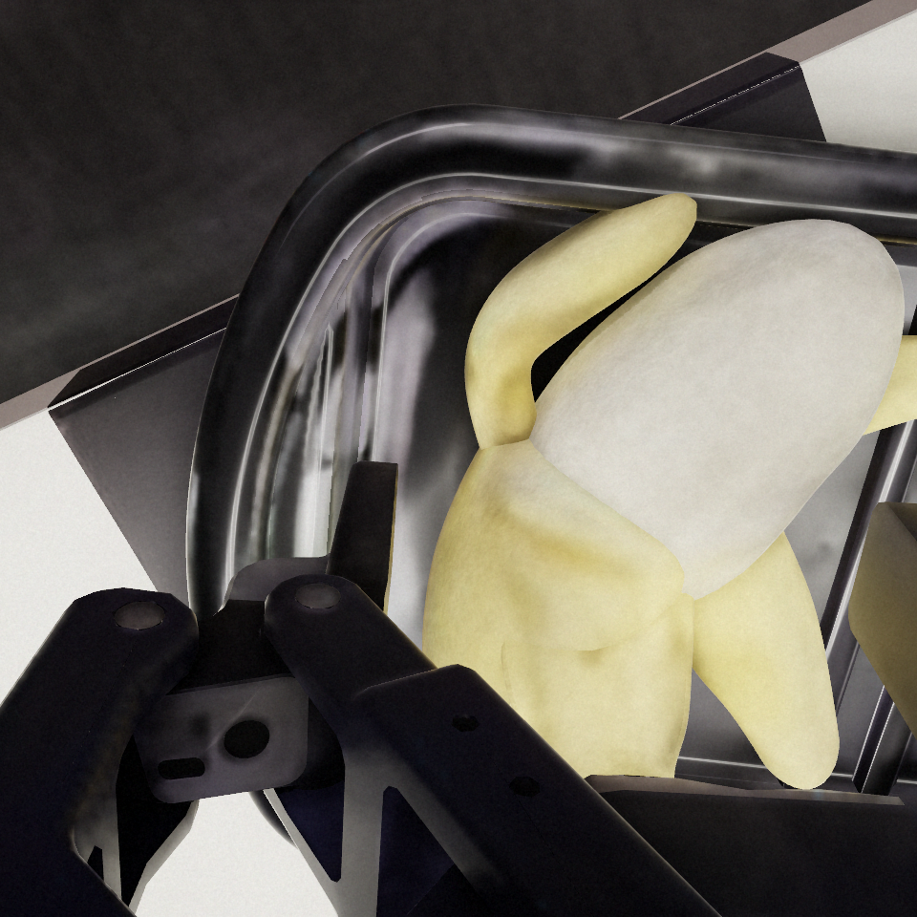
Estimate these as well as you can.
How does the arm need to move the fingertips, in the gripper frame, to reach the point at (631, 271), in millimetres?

0 to the right, 37 up and 8 forward

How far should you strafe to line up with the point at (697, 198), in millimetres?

10 to the right

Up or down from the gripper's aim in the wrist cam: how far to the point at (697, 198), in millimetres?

47 up

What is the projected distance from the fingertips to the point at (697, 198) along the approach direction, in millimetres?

12

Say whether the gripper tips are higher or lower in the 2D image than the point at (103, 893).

higher

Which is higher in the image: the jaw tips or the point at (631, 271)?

the point at (631, 271)

